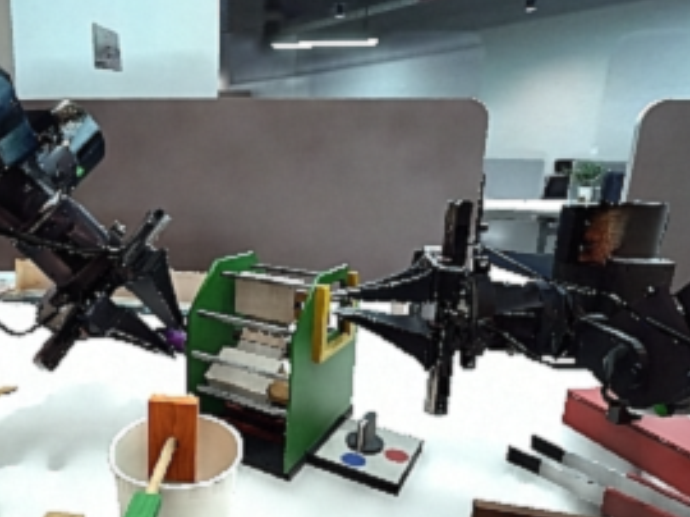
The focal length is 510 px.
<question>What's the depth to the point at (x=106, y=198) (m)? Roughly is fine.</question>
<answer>0.84 m</answer>
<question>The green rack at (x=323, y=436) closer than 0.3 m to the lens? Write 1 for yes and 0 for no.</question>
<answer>0</answer>
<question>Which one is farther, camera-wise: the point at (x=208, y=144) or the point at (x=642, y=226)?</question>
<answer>the point at (x=208, y=144)</answer>
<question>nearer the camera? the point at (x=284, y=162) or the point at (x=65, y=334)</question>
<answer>the point at (x=65, y=334)</answer>
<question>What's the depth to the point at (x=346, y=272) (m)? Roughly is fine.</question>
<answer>0.44 m</answer>
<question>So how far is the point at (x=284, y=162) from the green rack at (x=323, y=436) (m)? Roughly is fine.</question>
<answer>0.52 m</answer>
